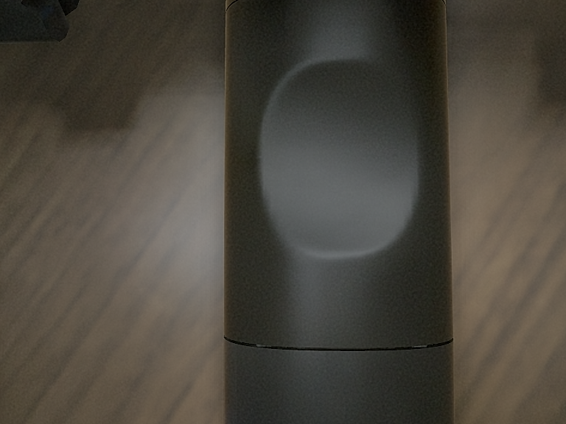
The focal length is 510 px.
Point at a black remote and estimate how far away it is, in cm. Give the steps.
Location: (311, 259)
Opposite edges: (224, 174), (450, 174)
Apparent size = 450 - 224 = 226 px
Real size ≈ 3.9 cm
Depth = focal length · real size / apparent size = 510 · 3.9 / 226 = 8.8 cm
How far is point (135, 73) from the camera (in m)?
0.107
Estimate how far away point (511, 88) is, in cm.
10.5
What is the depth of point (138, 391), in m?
0.104
